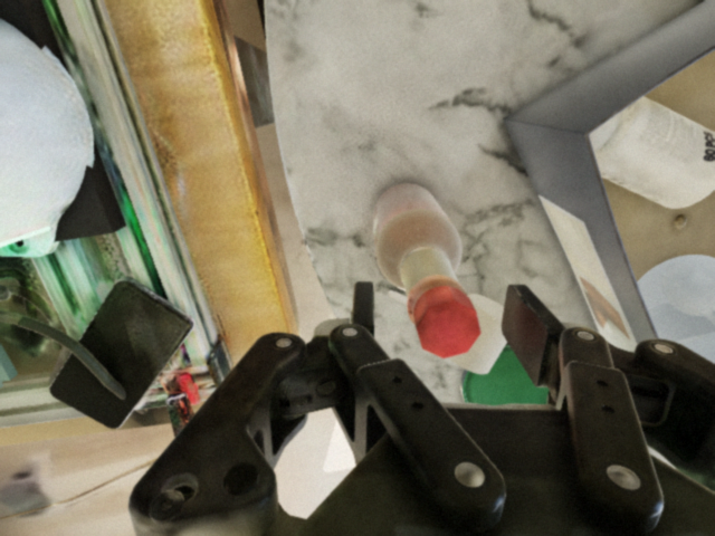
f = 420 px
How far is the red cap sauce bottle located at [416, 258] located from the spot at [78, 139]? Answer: 23.8 centimetres
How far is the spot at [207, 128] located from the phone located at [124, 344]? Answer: 19.3 centimetres
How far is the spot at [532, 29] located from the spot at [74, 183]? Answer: 32.6 centimetres
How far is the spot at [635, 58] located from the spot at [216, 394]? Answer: 27.0 centimetres
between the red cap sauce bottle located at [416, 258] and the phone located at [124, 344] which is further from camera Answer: the phone
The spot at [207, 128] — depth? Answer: 33.1 centimetres
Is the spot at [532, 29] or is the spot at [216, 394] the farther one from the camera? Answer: the spot at [532, 29]
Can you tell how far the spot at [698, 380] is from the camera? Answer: 10.2 centimetres
